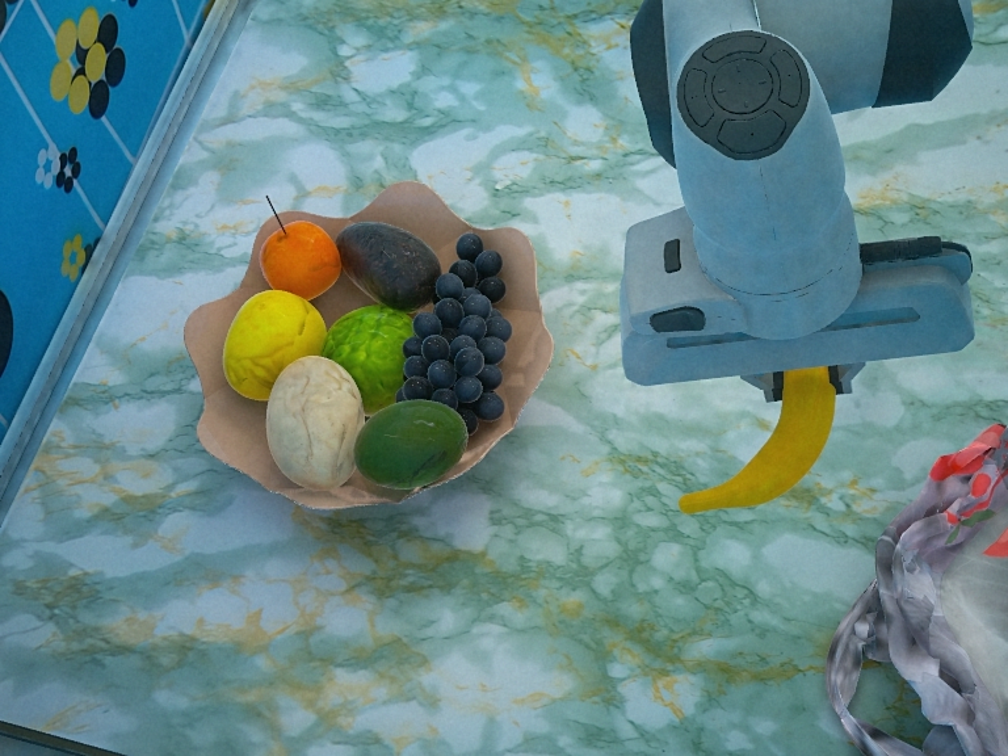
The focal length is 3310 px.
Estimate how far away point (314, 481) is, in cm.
211.9
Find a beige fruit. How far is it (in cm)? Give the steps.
Pixel: (303, 419)
Opposite edges: (301, 485), (327, 358)
Size in the image = √((327 - 301)² + (485 - 358)²) = 130 px
Actual size ≈ 8.4 cm
Depth = focal length · actual size / size in the image = 3310 · 8.4 / 130 = 213.9 cm
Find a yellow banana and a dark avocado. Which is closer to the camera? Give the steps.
Yellow banana: at (798, 416), depth ≈ 191.1 cm
Dark avocado: at (381, 259), depth ≈ 217.2 cm
Comparison: 191.1 < 217.2
Closer to the camera: yellow banana
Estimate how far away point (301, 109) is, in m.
2.362
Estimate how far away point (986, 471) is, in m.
2.063
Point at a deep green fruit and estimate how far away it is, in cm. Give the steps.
Pixel: (403, 428)
Opposite edges: (353, 457), (467, 431)
Size in the image = √((467 - 353)² + (457 - 431)²) = 117 px
Actual size ≈ 7.4 cm
Depth = focal length · actual size / size in the image = 3310 · 7.4 / 117 = 209.4 cm
